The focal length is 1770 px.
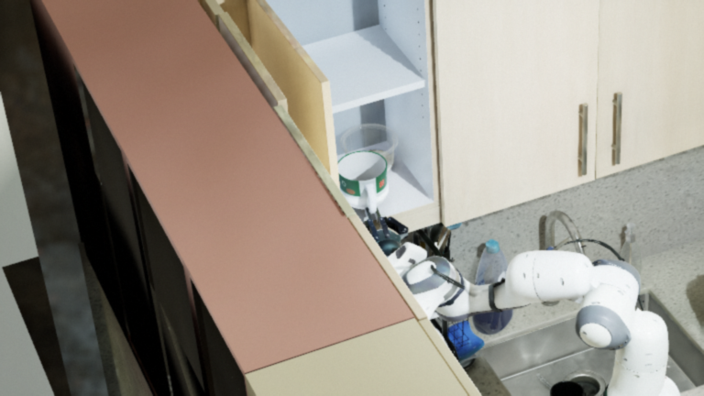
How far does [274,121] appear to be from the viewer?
3.222 metres

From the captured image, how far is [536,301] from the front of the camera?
12.367 feet

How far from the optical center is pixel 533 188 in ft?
13.869

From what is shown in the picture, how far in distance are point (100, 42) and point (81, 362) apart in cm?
119.7

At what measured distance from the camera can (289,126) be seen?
3.202 meters

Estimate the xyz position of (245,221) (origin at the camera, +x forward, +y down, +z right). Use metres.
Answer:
(2.995, 0.040, -0.181)

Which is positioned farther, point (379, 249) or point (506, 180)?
point (506, 180)

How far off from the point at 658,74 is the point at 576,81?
23.0 centimetres

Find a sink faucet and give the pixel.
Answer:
[550, 218]

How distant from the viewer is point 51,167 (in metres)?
4.064

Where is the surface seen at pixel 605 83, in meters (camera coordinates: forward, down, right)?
(4.135, -0.266, 0.592)

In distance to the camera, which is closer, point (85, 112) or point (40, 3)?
point (40, 3)

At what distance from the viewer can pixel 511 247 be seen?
15.518 ft

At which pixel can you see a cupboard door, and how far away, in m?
(542,61), 4.014 m

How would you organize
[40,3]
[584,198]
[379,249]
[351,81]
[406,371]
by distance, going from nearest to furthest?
[406,371], [379,249], [40,3], [351,81], [584,198]

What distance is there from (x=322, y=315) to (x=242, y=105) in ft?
2.022

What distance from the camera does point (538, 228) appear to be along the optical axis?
472.9 cm

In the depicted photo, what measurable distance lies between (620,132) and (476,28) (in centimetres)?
52.4

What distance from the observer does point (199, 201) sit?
120.01 inches
